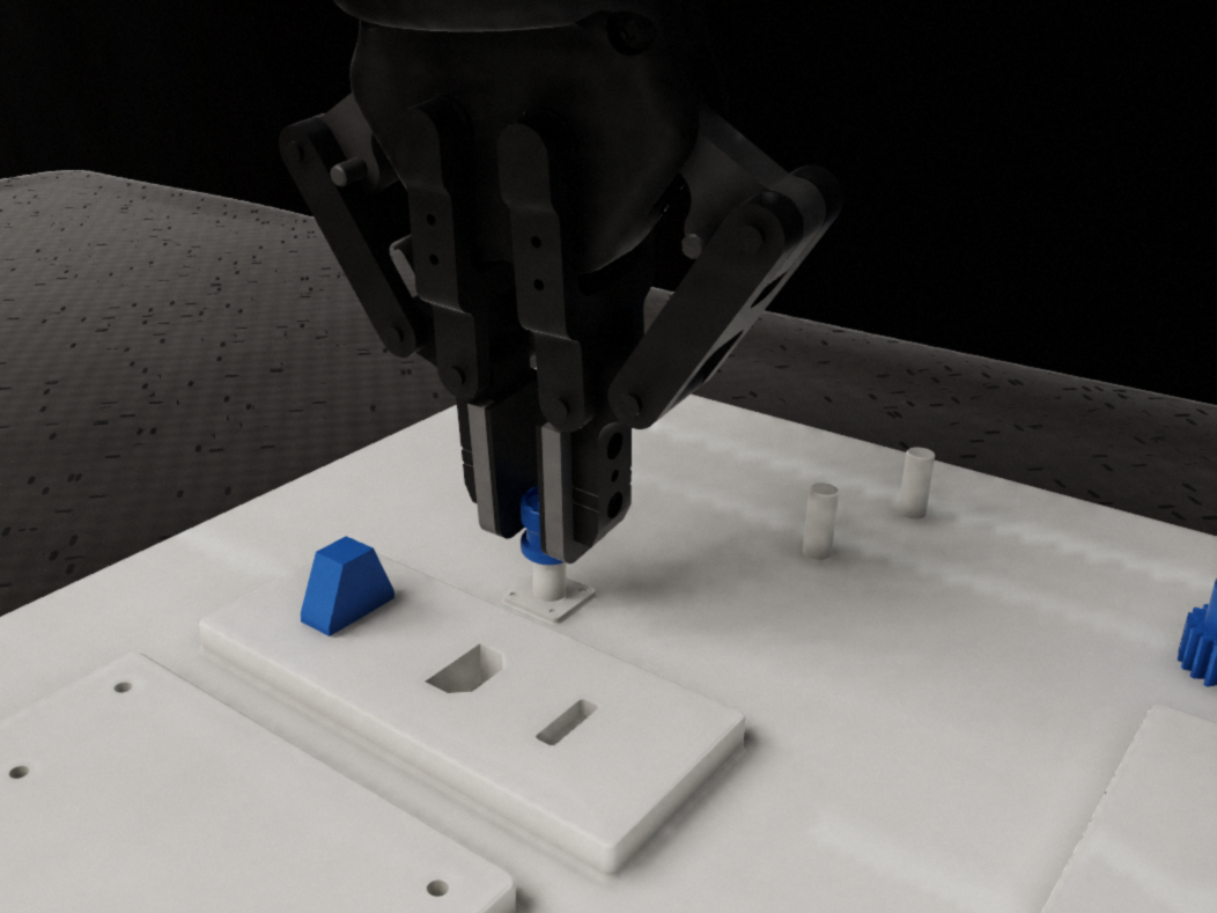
> From this photo, how wide is the small blue block seen at <338, 583>?
2.0 cm
> Where along the depth axis is the small blue block seen at <338, 583>, counting from the camera?
Options: 51.2 cm | 27.5 cm
27.5 cm
